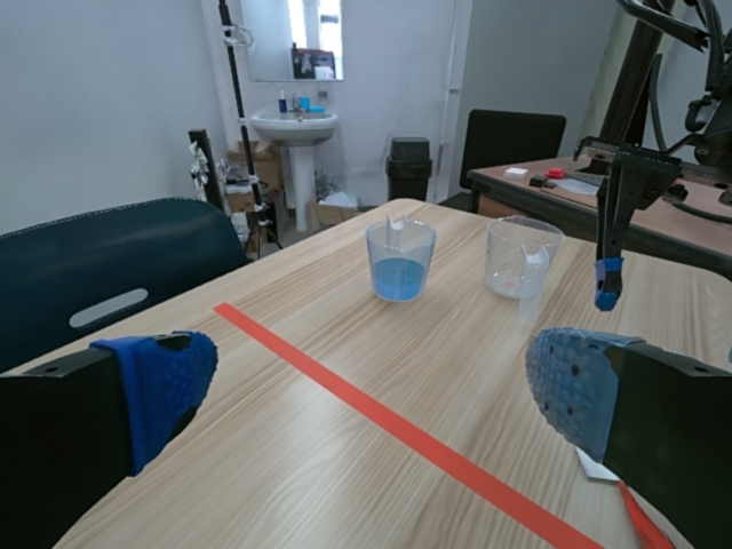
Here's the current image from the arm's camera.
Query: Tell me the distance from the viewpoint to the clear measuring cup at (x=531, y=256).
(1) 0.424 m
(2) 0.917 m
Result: (1)
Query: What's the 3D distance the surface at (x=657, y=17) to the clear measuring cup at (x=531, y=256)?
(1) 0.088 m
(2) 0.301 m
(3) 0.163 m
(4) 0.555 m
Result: (2)
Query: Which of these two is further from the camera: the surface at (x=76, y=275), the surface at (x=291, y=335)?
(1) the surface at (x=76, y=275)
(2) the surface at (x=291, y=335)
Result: (1)
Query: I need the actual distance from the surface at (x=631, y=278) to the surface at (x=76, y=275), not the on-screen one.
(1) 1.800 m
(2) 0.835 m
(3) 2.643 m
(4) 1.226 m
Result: (2)
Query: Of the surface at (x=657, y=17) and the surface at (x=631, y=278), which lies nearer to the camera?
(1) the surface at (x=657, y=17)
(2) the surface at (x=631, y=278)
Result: (1)
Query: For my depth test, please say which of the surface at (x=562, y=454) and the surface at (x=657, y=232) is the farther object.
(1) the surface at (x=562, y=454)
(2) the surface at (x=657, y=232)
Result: (2)
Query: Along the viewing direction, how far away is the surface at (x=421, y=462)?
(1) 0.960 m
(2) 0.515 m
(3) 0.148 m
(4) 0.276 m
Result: (4)
